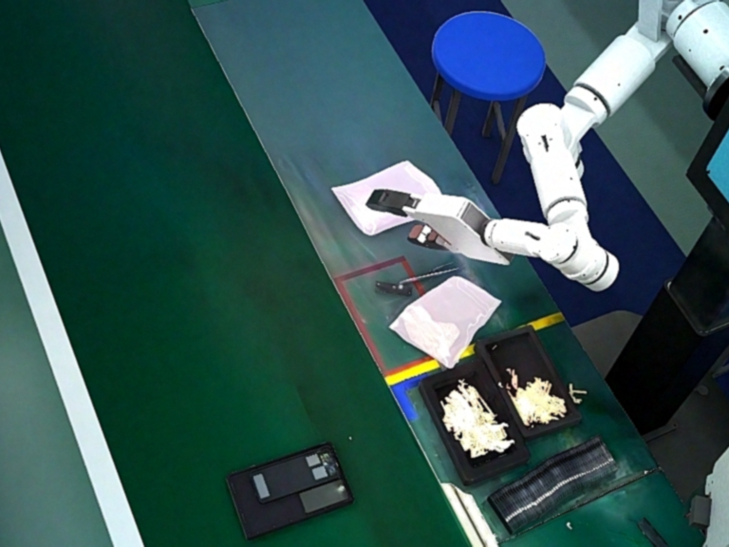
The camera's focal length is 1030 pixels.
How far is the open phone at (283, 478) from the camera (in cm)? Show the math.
True size ≈ 14.9 cm
Edges: (253, 489), (335, 461)
Apparent size = √((335 - 253)² + (489 - 461)²) = 87 px
Depth = focal length × true size / apparent size = 1030 × 14.9 / 87 = 176.4 cm
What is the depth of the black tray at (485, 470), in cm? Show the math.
True size ≈ 21.8 cm
Edges: (449, 368), (499, 474)
Apparent size = √((499 - 449)² + (474 - 368)²) = 117 px
Depth = focal length × true size / apparent size = 1030 × 21.8 / 117 = 191.9 cm
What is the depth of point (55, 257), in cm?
195.3
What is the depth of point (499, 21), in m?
2.92
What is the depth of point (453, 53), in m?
2.82
